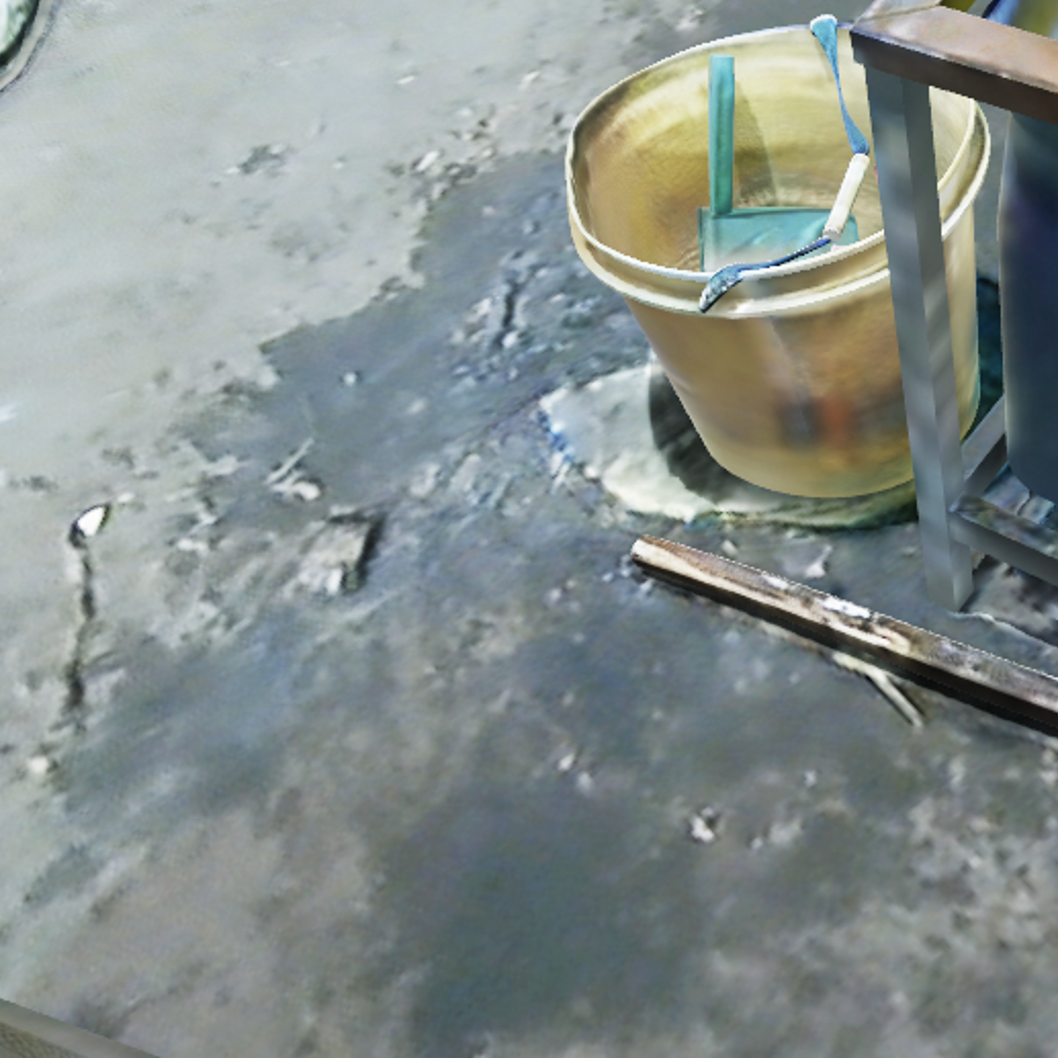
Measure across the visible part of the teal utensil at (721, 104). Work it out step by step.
Physical size ≈ 7.9 cm
Edges: (721, 53), (721, 169)
Size in the image = 169 - 53 = 116 px
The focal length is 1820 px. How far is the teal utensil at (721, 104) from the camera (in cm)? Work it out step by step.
Depth = focal length · physical size / size in the image = 1820 · 7.9 / 116 = 123.9 cm
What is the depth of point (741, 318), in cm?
115.2
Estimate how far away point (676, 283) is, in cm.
114.4
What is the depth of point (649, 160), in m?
1.303
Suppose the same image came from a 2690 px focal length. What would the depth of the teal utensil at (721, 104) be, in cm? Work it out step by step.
Depth = focal length · physical size / size in the image = 2690 · 7.9 / 116 = 183.2 cm
